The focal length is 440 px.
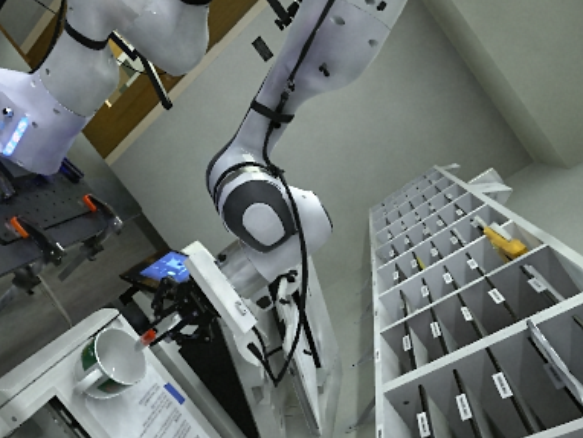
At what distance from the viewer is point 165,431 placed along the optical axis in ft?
2.729

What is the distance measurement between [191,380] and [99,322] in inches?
10.42

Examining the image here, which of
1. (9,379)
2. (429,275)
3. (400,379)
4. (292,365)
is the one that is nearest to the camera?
(9,379)

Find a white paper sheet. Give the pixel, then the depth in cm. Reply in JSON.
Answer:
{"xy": [157, 415], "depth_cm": 83.9}

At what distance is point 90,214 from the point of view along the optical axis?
0.887 m

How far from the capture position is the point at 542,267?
1.008 meters

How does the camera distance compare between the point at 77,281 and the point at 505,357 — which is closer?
the point at 505,357

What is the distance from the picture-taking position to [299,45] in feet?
1.784

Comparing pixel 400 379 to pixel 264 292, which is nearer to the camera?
pixel 264 292

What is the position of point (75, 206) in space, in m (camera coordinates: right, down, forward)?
(-0.445, -0.024, 0.840)

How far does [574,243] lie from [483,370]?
1.020 meters

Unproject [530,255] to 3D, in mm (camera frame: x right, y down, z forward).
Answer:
(482, 88, 1007)

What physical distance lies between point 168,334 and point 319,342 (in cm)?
67.8

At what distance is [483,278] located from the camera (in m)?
1.032

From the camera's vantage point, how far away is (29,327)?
5.891 ft

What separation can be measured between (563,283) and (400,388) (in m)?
0.433

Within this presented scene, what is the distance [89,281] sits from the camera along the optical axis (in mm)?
2319

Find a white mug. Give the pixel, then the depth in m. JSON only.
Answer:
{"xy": [109, 367], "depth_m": 0.798}

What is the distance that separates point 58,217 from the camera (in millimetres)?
778
